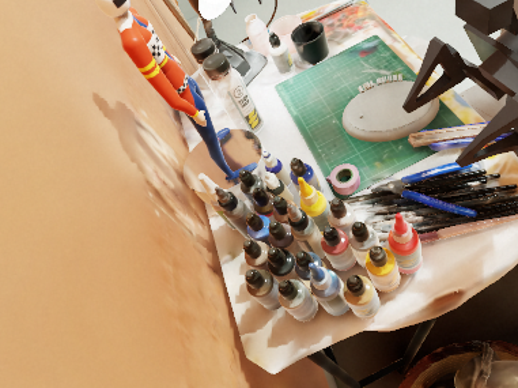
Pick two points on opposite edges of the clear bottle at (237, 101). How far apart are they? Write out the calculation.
Physical span ~ 4.9 cm
Edges: (224, 109), (250, 95)
Span in the image = sqrt((250 - 224)**2 + (109 - 95)**2) = 30 px
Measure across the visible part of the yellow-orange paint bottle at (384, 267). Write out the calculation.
Physical span ~ 3.2 cm
Edges: (368, 272), (396, 264)
Span in the image = sqrt((396 - 368)**2 + (272 - 264)**2) = 29 px
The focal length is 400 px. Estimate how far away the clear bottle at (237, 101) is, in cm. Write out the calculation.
Distance = focal length * physical span / span in the image = 400 * 4.9 / 30 = 65.3 cm
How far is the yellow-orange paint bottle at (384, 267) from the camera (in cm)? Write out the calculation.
Distance = focal length * physical span / span in the image = 400 * 3.2 / 29 = 44.1 cm
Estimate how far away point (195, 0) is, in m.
0.60
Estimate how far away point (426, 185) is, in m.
0.54
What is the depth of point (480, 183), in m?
0.52
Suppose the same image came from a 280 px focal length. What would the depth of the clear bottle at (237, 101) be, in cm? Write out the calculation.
Distance = focal length * physical span / span in the image = 280 * 4.9 / 30 = 45.7 cm
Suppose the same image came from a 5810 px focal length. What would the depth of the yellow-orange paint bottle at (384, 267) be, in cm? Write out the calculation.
Distance = focal length * physical span / span in the image = 5810 * 3.2 / 29 = 641.1 cm
